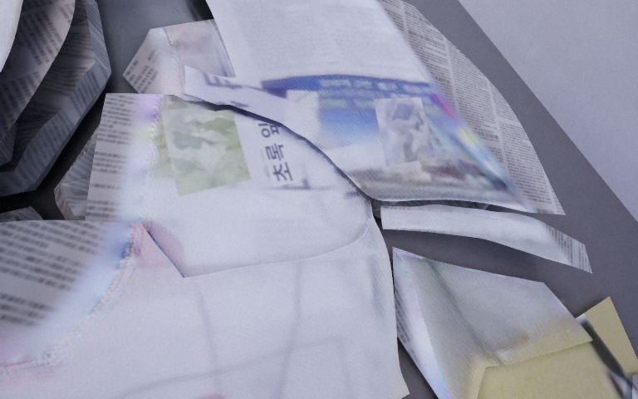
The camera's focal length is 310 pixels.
What is the distance between the camera and the newspaper scrap @ (468,306)? Use a full sentence.
Along the camera's viewing axis, the newspaper scrap @ (468,306) is 26 cm out.
Can you tell if point (416,3) is closer to the camera than point (185,140)?
No.
How far does point (360,155) sit from point (185,140)? Use a full sentence.
A string stretched from point (185,140) to point (360,155) would measure 13 cm.
Estimate the distance between the camera and point (360,155). Use a full sentence.
The distance between the lens and point (360,155) is 25 cm.
Checking: how far is point (80,76) from my camera right now? Use a full sentence.
From where the picture was taken, point (80,76) is about 20 cm away.
Tell me how far into the scene point (486,285) sits, measured from the camera. Use a full sentence.
The estimated depth of point (486,285) from the camera is 28 cm.
What's the camera's distance to point (49,29)? Use a full sentence.
Point (49,29) sits 18 cm from the camera.
I'd like to know the distance between point (416,3) and the newspaper scrap @ (468,306). Use a full sentence.
The Euclidean distance from point (416,3) to the newspaper scrap @ (468,306) measures 40 cm.
